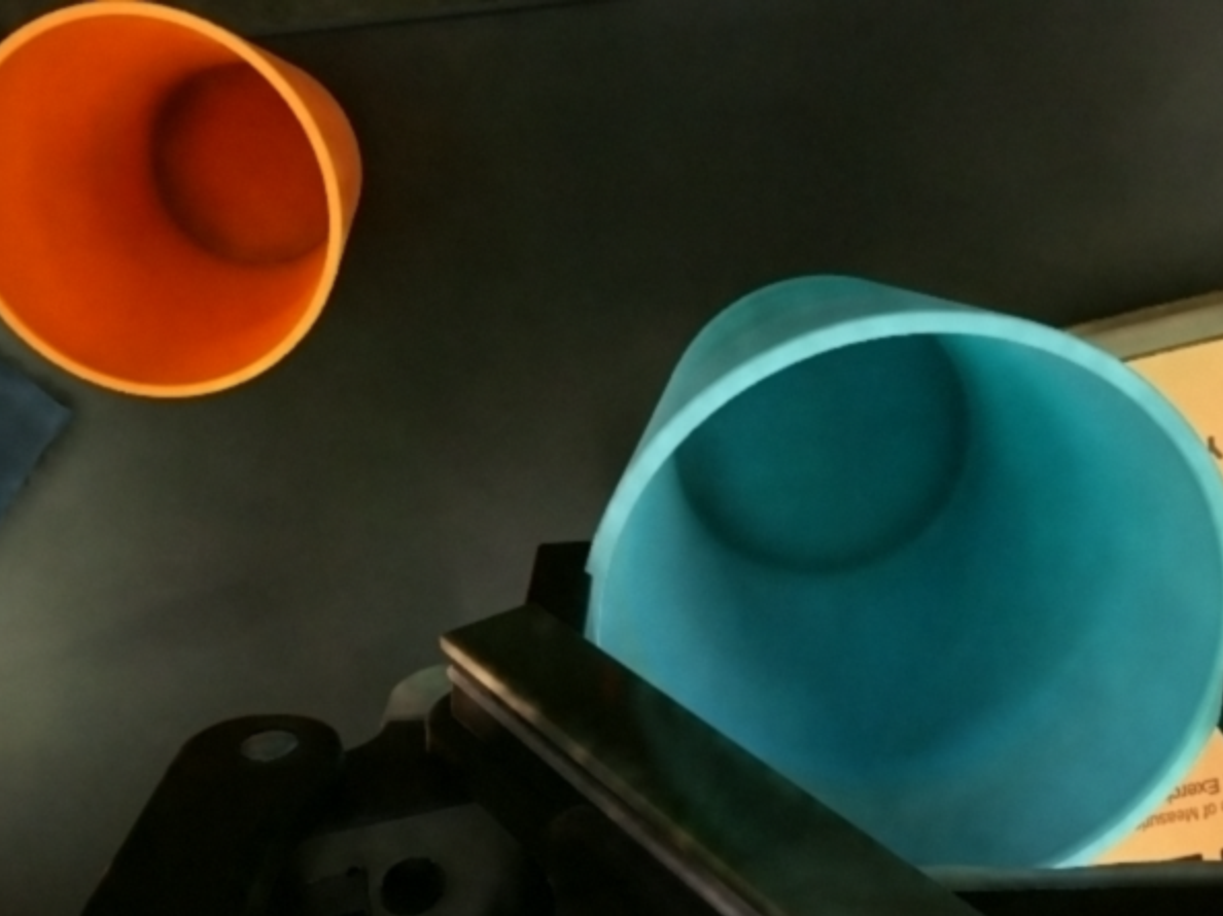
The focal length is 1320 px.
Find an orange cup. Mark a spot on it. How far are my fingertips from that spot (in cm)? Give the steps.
Where the fingertips would meet: at (883, 581), depth ≈ 17.3 cm
Orange cup: at (73, 208), depth ≈ 30.4 cm
Ahead = object depth − fingertip depth = 30.4 − 17.3 = 13.1 cm
Right of the fingertips ≈ -16.5 cm
Down from the fingertips ≈ -7.7 cm
Straight-line distance = √(ahead² + right² + down²) = √(13.1² + (-16.5)² + (-7.7)²) = 22.4 cm
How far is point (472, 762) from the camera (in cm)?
11.0
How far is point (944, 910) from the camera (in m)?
0.08
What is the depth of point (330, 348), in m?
0.36
